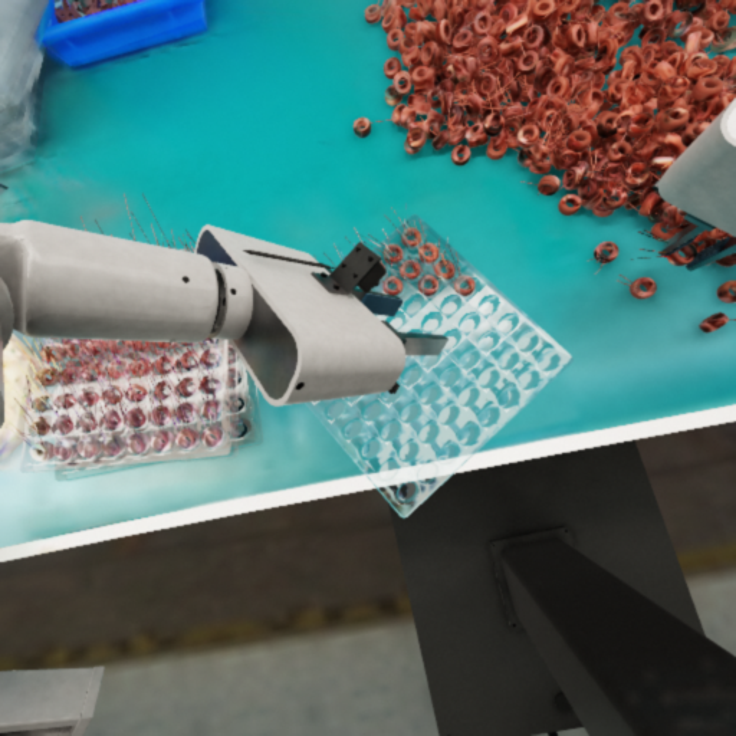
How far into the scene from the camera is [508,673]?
76.9cm

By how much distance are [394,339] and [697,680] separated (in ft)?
1.432

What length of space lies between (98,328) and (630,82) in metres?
0.639

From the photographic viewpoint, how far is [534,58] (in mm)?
490

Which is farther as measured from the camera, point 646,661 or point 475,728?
point 475,728

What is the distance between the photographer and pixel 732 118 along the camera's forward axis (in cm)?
25.8

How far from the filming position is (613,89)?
1.540ft

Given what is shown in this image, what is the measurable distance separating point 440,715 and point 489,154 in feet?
3.456

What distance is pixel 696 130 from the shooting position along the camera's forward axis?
1.338ft

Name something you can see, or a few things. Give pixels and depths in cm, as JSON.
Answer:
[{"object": "copper coil", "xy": [511, 48], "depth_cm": 49.0}]

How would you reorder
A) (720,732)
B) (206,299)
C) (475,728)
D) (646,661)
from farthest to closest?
(475,728) → (646,661) → (720,732) → (206,299)

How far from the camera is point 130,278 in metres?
0.172

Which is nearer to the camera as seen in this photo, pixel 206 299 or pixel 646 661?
pixel 206 299

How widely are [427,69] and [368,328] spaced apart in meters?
0.488

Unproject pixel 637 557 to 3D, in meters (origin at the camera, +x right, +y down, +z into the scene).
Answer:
(0.571, 0.400, 0.781)

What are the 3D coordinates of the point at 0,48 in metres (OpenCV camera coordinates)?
(-0.471, -0.410, 0.473)

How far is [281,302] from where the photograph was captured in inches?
8.19

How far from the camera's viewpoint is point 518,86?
503 millimetres
